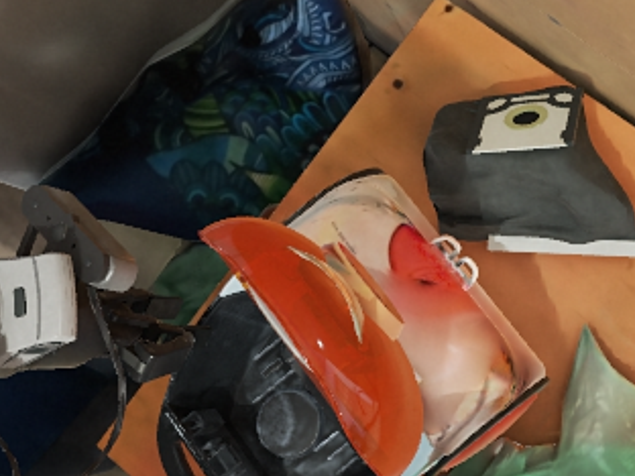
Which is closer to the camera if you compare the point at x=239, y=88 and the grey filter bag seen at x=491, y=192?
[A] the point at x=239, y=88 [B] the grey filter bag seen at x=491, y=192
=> B
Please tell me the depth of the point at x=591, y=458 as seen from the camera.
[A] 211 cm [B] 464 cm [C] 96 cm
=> C
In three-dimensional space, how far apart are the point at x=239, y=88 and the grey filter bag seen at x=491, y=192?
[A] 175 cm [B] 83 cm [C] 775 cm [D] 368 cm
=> B
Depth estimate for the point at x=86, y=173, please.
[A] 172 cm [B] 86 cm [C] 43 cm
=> A
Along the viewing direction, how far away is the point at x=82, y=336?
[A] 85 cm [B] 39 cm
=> A
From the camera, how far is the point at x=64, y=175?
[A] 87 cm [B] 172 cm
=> B
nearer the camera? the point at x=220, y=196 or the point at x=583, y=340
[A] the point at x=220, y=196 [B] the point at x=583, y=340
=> B
